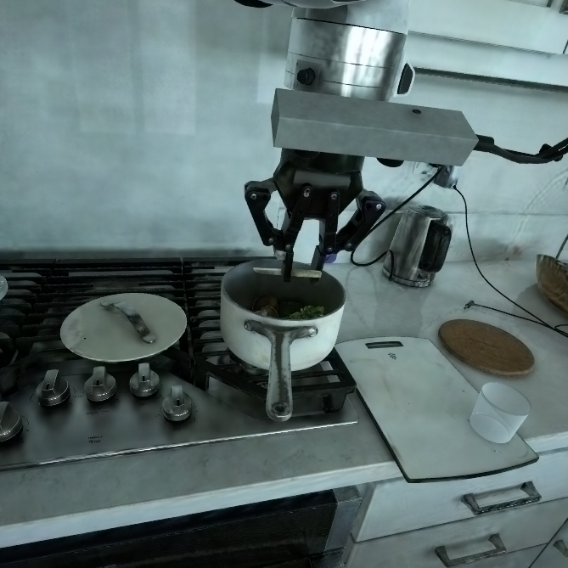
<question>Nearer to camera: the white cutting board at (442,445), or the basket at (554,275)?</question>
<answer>Going with the white cutting board.</answer>
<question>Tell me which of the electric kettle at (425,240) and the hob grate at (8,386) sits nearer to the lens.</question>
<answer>The hob grate is the nearer one.</answer>
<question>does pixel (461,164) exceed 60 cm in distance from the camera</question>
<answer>No</answer>
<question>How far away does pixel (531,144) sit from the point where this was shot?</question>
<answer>About 113.3 cm from the camera.</answer>
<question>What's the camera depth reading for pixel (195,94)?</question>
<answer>Somewhere near 82.2 cm.</answer>
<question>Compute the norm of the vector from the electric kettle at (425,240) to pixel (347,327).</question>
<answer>Looks like 33.4 cm.</answer>
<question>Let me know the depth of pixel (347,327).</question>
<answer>I'd say 83.4 cm.</answer>
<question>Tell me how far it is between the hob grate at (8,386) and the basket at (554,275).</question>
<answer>It's about 118.8 cm.</answer>
